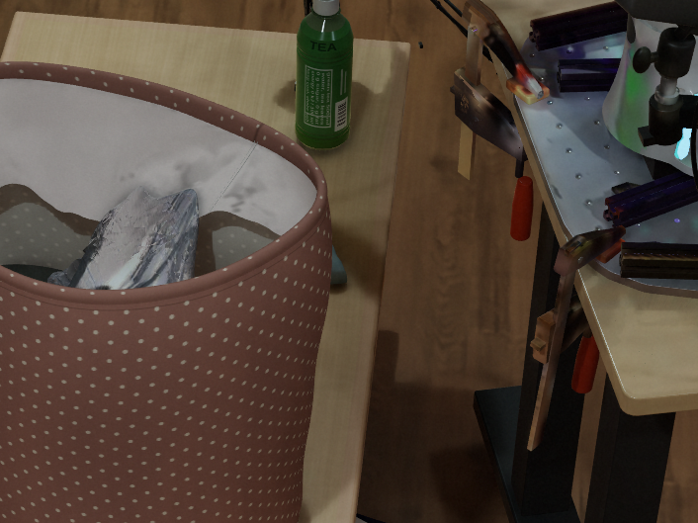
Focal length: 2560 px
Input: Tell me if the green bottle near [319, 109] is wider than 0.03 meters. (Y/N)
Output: Y
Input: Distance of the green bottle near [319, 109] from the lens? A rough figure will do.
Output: Close to 3.0 meters.
